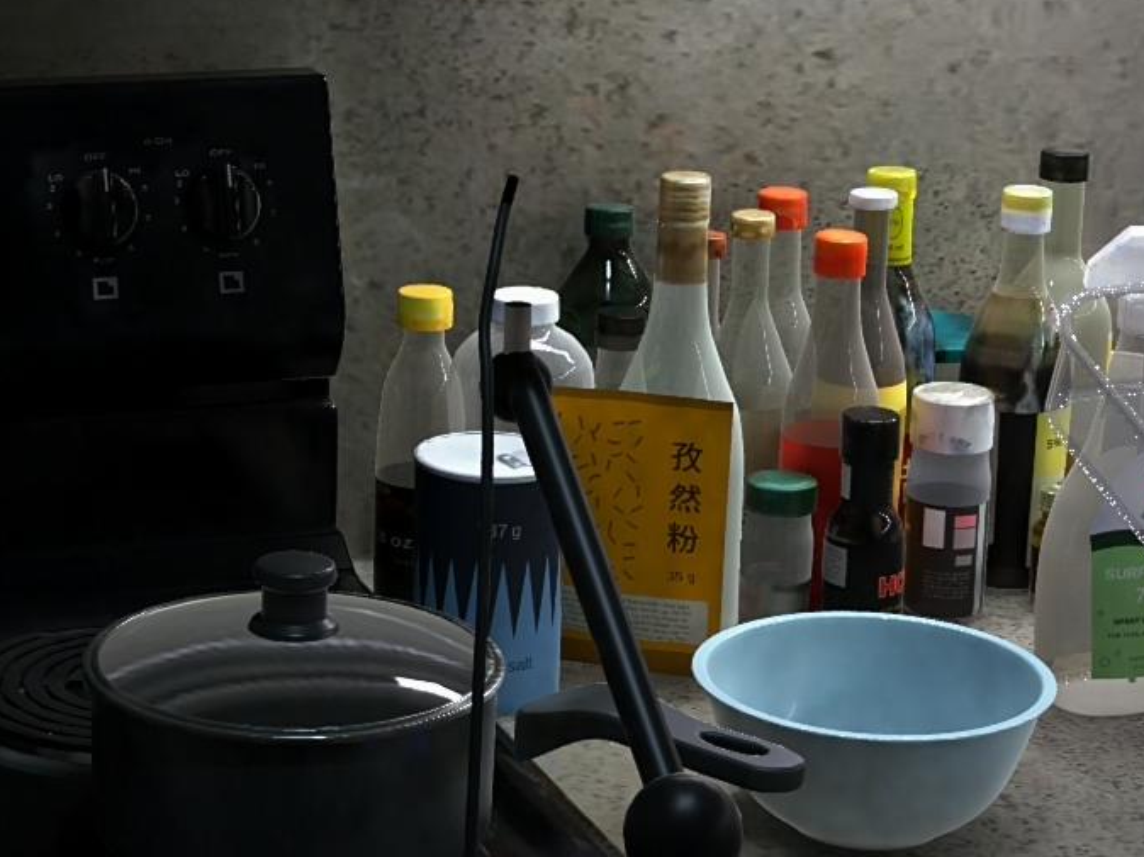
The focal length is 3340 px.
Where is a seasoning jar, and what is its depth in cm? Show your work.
Pixel: (946, 496)
Opposite edges: (941, 619), (954, 382)
Span in pixels = √((954 - 941)² + (619 - 382)²) = 237 px
Actual span ≈ 14.4 cm
Depth = focal length · actual span / span in pixels = 3340 · 14.4 / 237 = 202.9 cm
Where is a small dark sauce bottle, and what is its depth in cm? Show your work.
Pixel: (859, 528)
Opposite edges: (825, 535), (904, 538)
Span in pixels = √((904 - 825)² + (538 - 535)²) = 79 px
Actual span ≈ 4.5 cm
Depth = focal length · actual span / span in pixels = 3340 · 4.5 / 79 = 190.3 cm
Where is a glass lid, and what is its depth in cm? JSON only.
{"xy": [226, 669], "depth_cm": 149.5}
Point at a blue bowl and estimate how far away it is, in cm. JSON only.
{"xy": [930, 708], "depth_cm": 178.8}
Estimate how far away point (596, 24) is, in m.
2.088
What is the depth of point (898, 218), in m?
2.043
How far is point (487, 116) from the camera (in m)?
2.082
